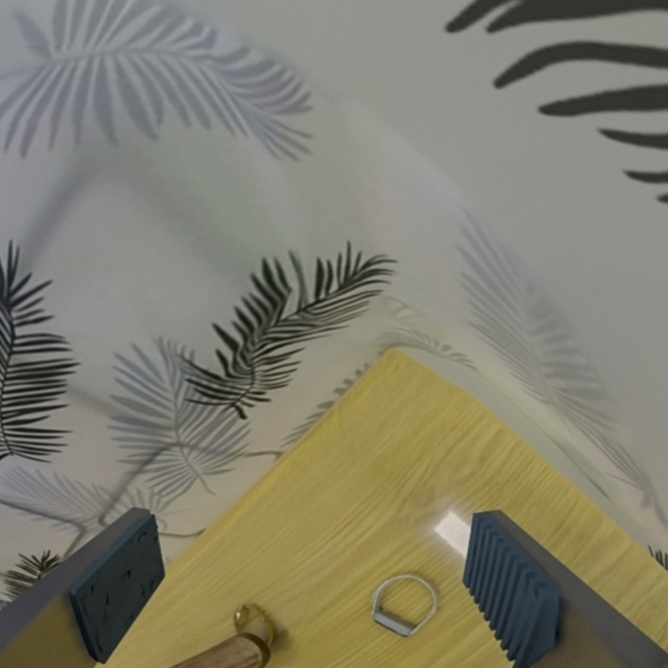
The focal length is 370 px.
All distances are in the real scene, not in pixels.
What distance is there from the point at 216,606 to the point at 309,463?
0.256 meters

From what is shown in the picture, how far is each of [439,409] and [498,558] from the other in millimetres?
356

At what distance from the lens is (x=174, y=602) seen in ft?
1.395

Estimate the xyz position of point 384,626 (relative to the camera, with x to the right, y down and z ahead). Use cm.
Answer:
(5.4, 30.0, 29.5)

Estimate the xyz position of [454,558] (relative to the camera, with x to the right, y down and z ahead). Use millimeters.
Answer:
(126, 231, 319)

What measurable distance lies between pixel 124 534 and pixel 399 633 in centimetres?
35.1

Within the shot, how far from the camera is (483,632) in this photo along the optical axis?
0.262 metres

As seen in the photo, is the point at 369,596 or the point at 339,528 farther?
the point at 339,528

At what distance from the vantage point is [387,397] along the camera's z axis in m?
0.454

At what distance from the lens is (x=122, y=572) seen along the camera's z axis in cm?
6.4

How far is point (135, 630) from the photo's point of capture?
42.1 centimetres

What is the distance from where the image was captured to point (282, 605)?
0.366m

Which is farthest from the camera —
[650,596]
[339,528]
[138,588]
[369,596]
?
[339,528]

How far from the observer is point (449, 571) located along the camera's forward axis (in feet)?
1.030

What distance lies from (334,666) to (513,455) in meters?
0.316

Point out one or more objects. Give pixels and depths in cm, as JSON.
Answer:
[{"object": "light grey band watch", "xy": [402, 631], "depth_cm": 28.3}, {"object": "brown wooden stand", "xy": [219, 665], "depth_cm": 28.5}]

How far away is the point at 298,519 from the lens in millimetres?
421

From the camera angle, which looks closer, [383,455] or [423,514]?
[423,514]
